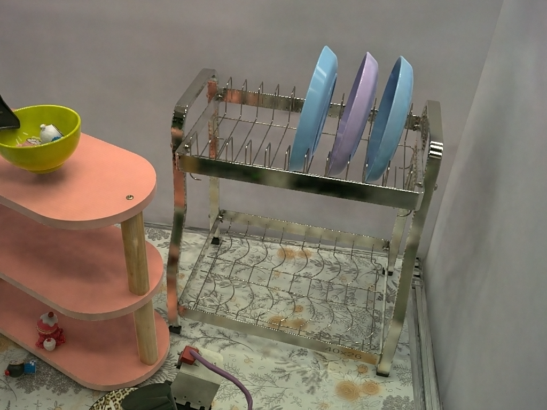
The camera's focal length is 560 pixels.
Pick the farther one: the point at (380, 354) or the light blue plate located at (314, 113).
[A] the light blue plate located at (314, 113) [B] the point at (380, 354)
[B] the point at (380, 354)
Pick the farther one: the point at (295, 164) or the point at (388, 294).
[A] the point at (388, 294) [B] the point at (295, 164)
[A] the point at (388, 294)
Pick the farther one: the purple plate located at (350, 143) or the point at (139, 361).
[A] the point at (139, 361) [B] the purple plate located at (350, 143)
[A] the point at (139, 361)
